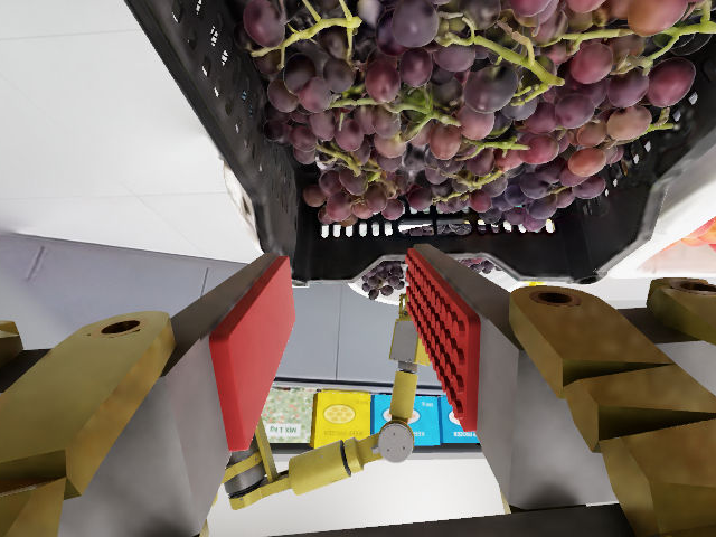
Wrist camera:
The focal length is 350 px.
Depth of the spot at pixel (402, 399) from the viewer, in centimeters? approximately 69.5cm
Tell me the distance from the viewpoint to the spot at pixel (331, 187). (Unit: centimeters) approximately 38.8cm
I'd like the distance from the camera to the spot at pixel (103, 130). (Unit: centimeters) approximately 134.5cm
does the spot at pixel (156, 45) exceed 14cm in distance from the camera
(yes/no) yes
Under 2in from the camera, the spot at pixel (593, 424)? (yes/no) yes
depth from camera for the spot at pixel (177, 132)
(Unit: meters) approximately 1.342m
